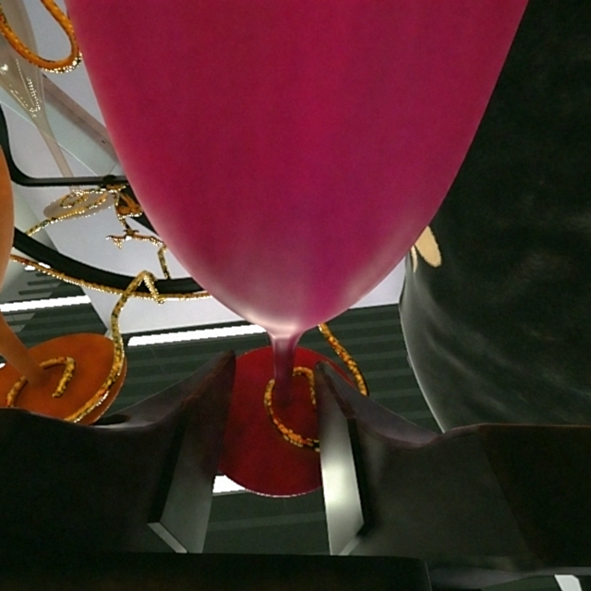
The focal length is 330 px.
the wine glass rack located at column 102, row 278 observed depth (meters):
0.250
sensor-to-point column 306, row 54 distance (meters):
0.037
farther from lens, point column 90, row 161 or point column 442, row 216:
point column 90, row 161
point column 72, row 349 or point column 186, row 569 farther away:
point column 72, row 349
dist the wine glass rack located at column 102, row 278 to point column 306, row 54 (meters):
0.259
